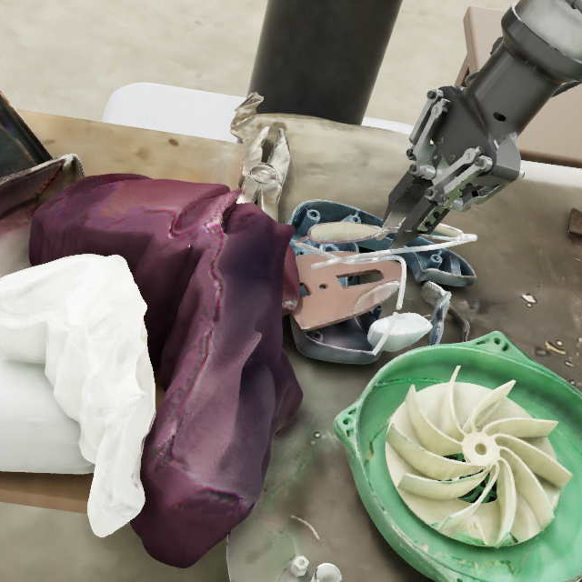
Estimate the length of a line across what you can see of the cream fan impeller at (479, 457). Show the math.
Physical span ~ 12.6 cm
Opposite edges: (391, 419), (559, 492)
Span in the image = sqrt((559 - 391)**2 + (492 - 419)**2) = 183 px
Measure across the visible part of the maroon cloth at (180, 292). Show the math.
Physical span ~ 25.7 cm
Opposite edges: (135, 173), (259, 499)
Span in the image = sqrt((259 - 135)**2 + (499 - 173)**2) = 349 px
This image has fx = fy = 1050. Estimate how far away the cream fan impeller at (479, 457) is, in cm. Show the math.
Depth = focal length * physical span / span in the image = 1050 * 12.6 / 183 = 72.3 cm
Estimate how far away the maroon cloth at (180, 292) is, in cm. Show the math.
Depth = focal length * physical span / span in the image = 1050 * 25.7 / 349 = 77.3 cm
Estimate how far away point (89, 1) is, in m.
2.067
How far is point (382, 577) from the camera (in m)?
0.717
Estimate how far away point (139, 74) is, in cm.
193.6
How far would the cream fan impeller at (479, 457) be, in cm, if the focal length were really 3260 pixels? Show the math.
Depth = focal length * physical span / span in the image = 3260 * 12.6 / 183 = 224.5 cm
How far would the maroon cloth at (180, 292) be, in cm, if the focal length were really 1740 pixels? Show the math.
Depth = focal length * physical span / span in the image = 1740 * 25.7 / 349 = 128.1 cm
